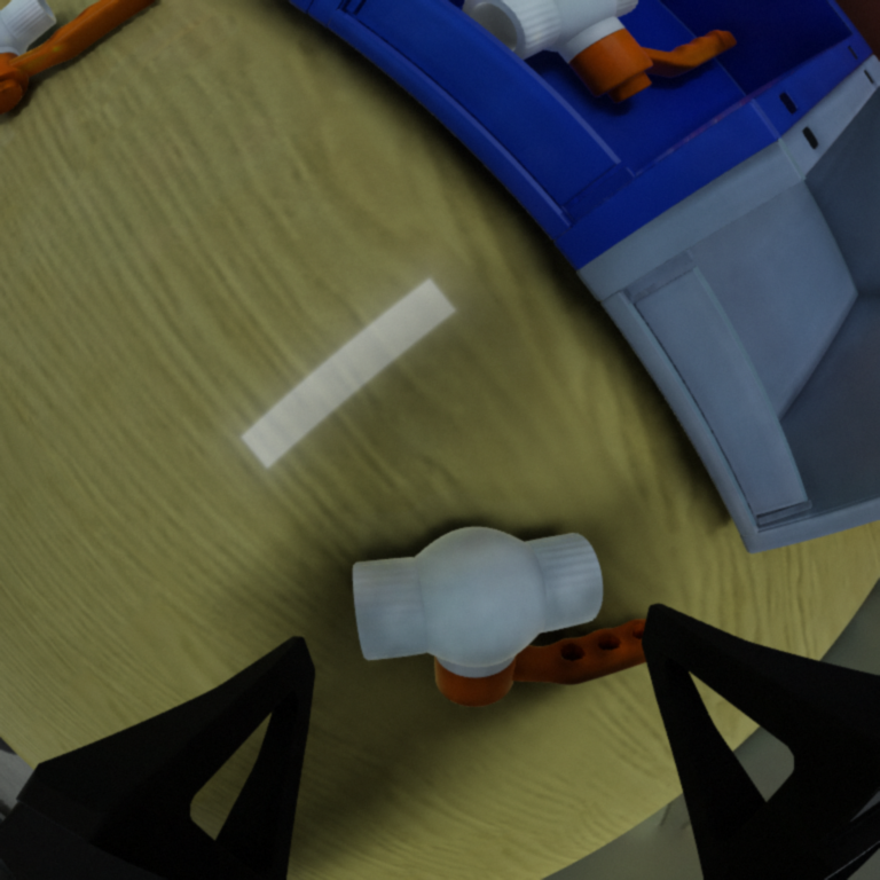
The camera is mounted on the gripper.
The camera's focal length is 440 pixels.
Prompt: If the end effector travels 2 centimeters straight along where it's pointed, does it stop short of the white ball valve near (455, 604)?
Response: No

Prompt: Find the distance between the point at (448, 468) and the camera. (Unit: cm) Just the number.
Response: 14.1

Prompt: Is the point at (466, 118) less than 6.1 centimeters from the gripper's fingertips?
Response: No

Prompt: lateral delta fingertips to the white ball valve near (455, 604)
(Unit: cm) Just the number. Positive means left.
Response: 0.5

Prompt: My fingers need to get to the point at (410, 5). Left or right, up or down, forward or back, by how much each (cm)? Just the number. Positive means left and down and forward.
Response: (1.8, -17.1, 3.1)

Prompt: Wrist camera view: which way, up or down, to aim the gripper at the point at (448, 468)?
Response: up

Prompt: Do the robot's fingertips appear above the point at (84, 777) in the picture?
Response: Yes

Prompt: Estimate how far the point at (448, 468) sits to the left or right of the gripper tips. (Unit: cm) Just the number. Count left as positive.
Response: 0.7

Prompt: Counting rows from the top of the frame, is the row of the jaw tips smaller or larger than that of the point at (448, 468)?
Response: Larger

